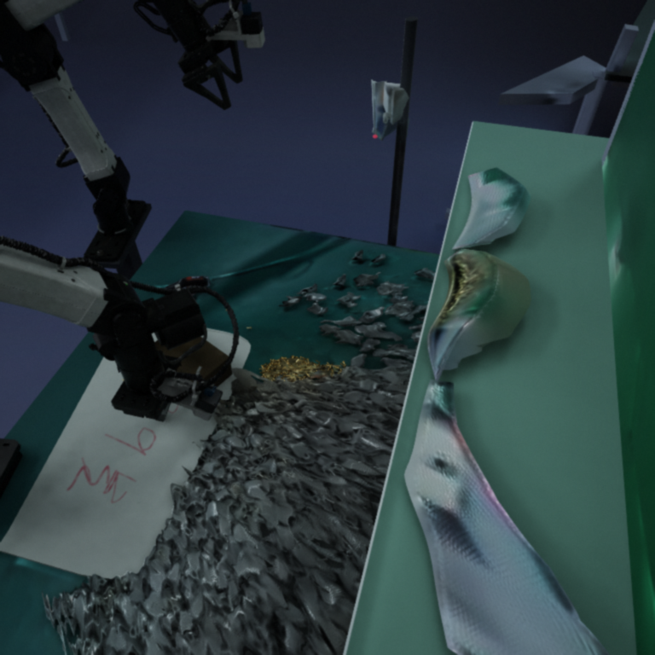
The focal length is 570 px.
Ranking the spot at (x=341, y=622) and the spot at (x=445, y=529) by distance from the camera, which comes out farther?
spot at (x=341, y=622)

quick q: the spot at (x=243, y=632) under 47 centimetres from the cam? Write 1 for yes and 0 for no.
0

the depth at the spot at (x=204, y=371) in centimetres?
92.7

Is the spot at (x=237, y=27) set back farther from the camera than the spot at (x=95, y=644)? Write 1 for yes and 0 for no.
1

